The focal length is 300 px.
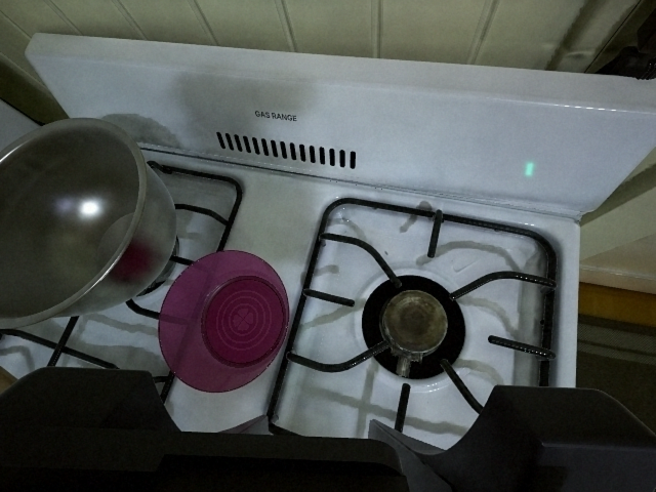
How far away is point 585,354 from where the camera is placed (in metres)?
1.02

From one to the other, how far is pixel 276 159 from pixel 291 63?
9.7 centimetres

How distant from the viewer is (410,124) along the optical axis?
0.26m

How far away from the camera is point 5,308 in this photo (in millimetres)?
233

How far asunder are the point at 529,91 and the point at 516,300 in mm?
188

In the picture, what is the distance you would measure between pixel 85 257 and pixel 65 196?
66 millimetres

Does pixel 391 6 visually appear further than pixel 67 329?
No

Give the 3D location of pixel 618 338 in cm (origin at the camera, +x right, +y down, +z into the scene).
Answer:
(100.2, 32.0, 101.9)

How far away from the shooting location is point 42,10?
31.1 cm

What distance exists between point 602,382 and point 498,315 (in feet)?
3.60

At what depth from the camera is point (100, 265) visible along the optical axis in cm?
31.4

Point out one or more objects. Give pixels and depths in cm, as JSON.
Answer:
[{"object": "pink bowl", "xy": [229, 321], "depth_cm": 30.2}, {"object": "burner grate", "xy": [546, 355], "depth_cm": 23.0}]

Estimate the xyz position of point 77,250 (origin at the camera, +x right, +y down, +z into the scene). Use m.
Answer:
(-0.266, 0.005, 0.314)

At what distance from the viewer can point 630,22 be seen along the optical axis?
0.20 meters

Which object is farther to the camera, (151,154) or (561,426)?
(151,154)

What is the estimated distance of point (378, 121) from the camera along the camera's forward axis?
10.34 inches

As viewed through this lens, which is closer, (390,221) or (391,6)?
(391,6)

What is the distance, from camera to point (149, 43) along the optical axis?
296 millimetres
